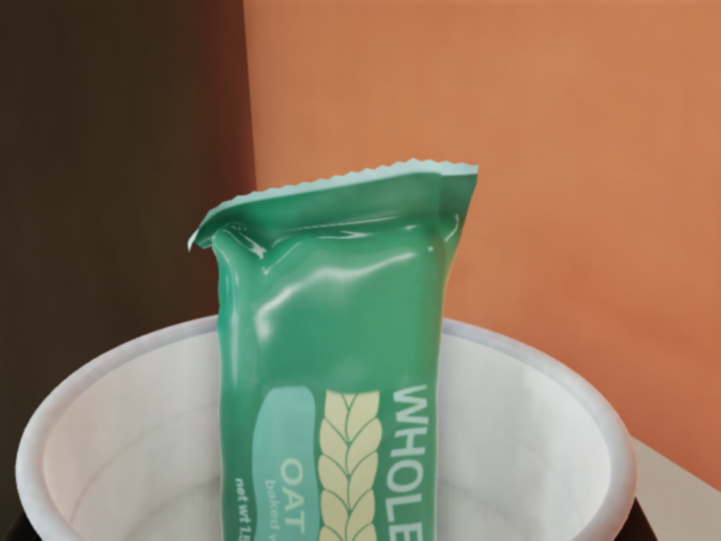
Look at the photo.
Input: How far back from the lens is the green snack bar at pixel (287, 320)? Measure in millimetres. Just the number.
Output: 148
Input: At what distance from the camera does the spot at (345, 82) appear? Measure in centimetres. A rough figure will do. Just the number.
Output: 46
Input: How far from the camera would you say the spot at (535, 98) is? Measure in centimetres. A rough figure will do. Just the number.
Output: 36
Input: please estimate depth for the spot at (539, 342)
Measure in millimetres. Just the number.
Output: 404
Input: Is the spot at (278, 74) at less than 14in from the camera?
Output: No
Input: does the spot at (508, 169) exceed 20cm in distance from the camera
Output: Yes
